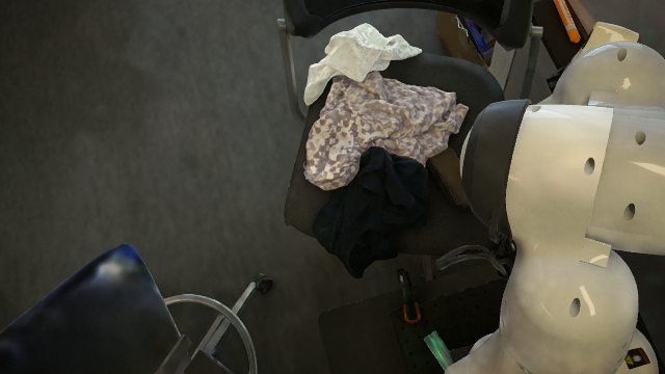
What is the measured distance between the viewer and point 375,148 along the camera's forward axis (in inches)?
44.55

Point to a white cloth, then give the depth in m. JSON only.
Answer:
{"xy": [371, 46], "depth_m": 1.204}

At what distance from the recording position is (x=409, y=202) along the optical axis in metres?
1.087

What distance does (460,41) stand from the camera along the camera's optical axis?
6.201 feet

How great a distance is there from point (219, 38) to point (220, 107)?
0.341m

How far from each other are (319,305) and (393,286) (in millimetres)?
276

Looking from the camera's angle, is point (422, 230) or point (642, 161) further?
point (422, 230)

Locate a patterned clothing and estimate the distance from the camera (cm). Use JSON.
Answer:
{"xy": [421, 128], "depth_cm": 116.6}

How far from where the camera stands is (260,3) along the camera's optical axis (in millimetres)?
2325

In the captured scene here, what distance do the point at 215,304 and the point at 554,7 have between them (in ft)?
4.177

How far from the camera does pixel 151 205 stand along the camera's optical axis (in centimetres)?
211.5

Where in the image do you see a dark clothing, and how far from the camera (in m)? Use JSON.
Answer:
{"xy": [353, 229], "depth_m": 1.138}

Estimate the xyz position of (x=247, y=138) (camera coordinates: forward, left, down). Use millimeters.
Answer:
(2130, 349, -199)

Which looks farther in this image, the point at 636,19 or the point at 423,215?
the point at 423,215

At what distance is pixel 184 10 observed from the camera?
94.00 inches

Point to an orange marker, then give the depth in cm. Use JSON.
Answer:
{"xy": [568, 26], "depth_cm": 105.1}

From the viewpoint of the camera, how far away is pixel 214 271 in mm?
1982

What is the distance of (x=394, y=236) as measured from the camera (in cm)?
113.5

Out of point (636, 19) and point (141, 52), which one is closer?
point (636, 19)

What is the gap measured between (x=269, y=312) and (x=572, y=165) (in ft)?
5.391

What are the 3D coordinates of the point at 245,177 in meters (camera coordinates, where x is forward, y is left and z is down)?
(2.079, 0.349, -0.040)
